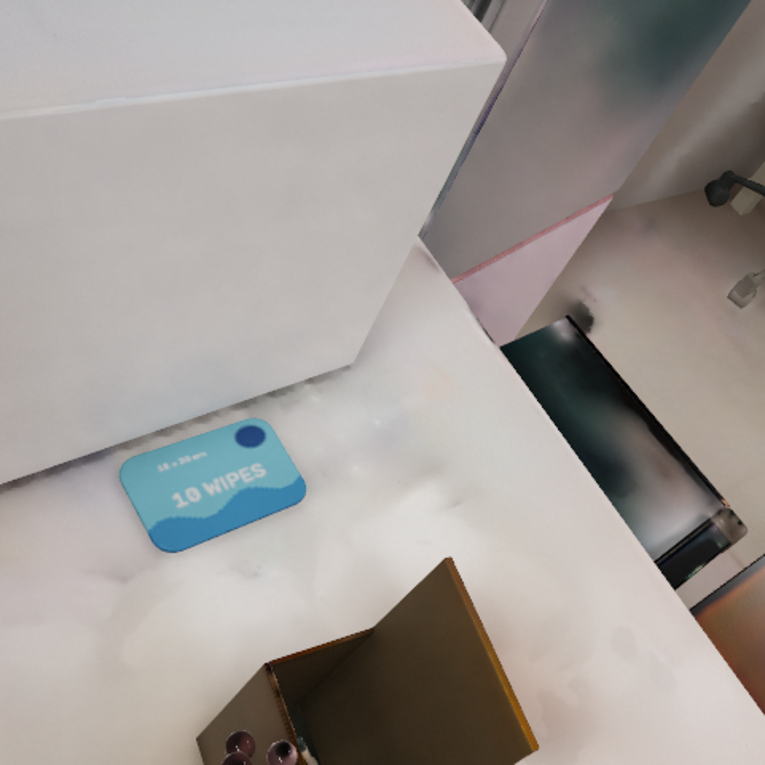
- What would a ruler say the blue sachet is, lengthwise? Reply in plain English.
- Best guess, 9.4 cm.
